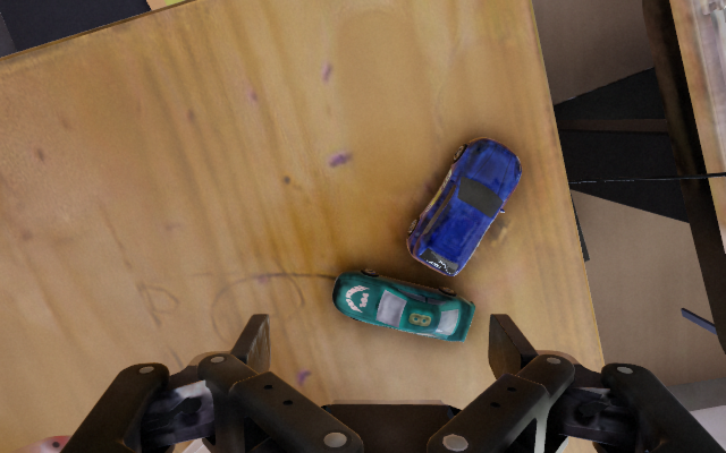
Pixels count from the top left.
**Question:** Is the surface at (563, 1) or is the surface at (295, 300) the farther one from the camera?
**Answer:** The surface at (563, 1) is the more distant one.

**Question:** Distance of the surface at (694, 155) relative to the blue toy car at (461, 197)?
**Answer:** About 48.6 cm apart.

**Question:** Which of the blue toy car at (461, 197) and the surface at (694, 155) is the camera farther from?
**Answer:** I'd go with the surface at (694, 155).

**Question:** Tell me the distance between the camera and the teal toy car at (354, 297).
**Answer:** 22.9 cm.

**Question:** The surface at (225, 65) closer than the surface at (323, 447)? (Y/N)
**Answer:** N

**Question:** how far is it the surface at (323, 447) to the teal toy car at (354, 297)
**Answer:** About 13.4 cm.

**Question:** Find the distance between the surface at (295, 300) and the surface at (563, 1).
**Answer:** roughly 115.4 cm

